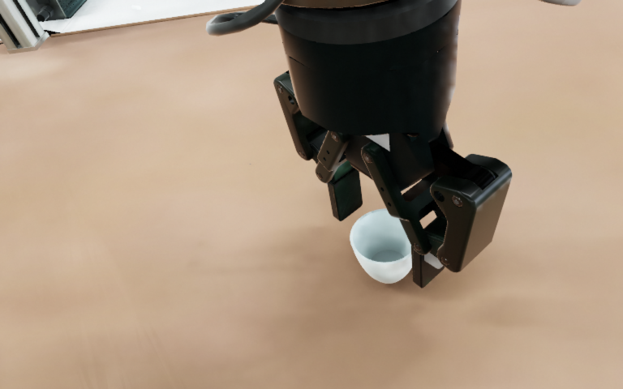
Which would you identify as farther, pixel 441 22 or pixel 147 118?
pixel 147 118

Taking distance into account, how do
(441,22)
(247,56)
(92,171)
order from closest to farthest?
(441,22) < (92,171) < (247,56)

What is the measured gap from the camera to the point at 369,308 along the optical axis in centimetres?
32.9

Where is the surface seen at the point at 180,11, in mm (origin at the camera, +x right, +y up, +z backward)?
(-187, 261, -705)

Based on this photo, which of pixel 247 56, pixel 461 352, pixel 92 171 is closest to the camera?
pixel 461 352

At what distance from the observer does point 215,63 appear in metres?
0.58

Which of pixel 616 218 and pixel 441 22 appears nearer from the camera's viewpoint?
pixel 441 22

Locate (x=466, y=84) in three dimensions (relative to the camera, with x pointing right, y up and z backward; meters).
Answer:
(0.148, 0.105, -0.472)

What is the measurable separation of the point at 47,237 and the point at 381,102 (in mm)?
354

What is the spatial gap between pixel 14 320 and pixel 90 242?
3.11 inches

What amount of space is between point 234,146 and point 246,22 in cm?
29.8

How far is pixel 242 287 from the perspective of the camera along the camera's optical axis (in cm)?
35.7

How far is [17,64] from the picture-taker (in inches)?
26.23

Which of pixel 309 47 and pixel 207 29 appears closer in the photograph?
pixel 309 47

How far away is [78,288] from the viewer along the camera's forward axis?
383 mm

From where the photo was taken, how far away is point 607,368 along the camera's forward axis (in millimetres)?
278

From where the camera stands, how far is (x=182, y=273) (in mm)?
376

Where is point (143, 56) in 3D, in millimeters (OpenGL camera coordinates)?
(-211, 174, -621)

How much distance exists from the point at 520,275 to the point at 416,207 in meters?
0.12

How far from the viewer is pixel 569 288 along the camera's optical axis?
31.4 centimetres

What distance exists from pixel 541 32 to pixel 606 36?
59 millimetres

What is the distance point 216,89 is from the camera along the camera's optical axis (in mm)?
541

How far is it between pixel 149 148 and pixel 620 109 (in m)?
0.43
